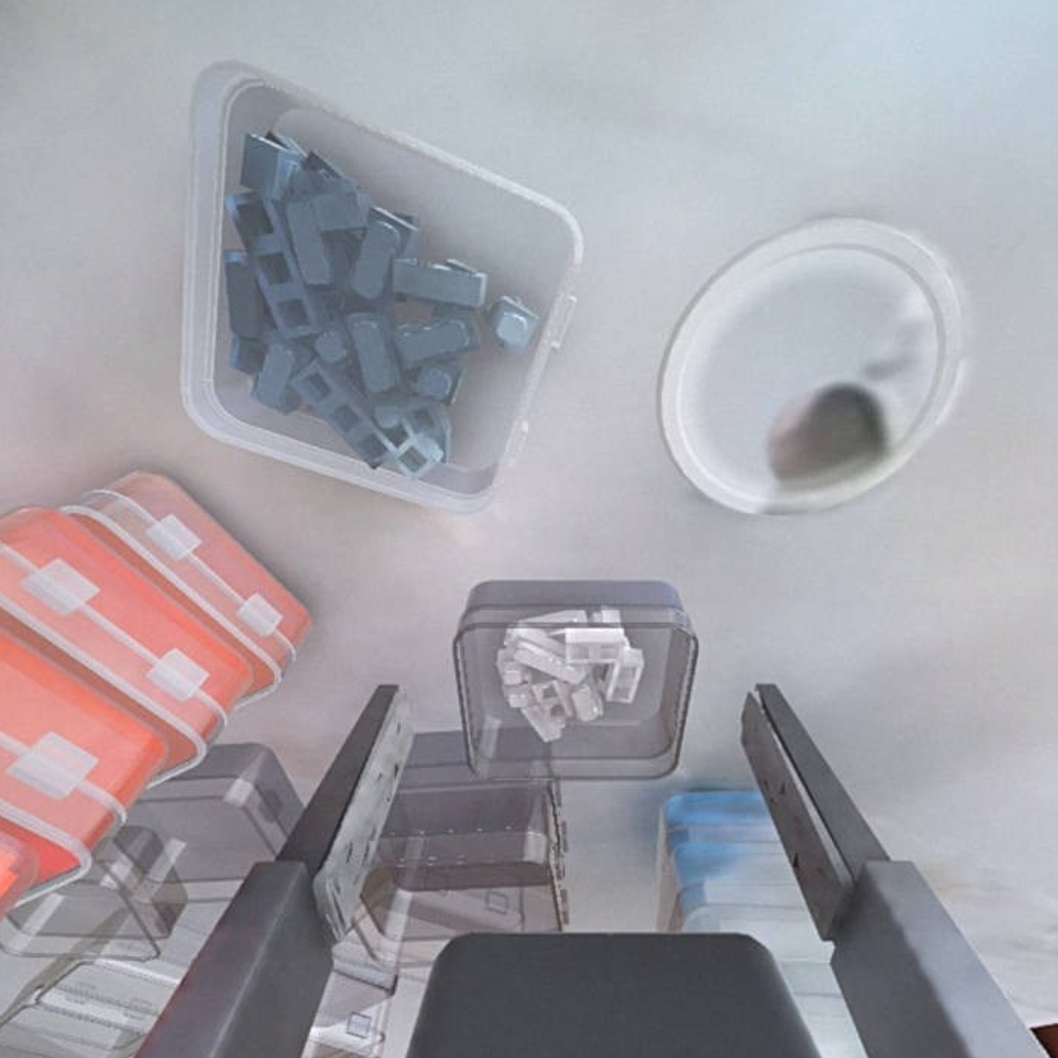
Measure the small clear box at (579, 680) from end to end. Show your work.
Physical span ≈ 5.5 cm
Opposite edges: (457, 680), (693, 680)
Apparent span = 693 - 457 = 236 px
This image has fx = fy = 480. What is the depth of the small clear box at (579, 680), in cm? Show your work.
Depth = focal length × physical span / apparent span = 480 × 5.5 / 236 = 11.2 cm
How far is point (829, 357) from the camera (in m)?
0.096
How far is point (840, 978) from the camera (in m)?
0.075
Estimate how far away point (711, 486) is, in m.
0.108
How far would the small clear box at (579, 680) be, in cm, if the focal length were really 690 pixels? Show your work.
Depth = focal length × physical span / apparent span = 690 × 5.5 / 236 = 16.1 cm
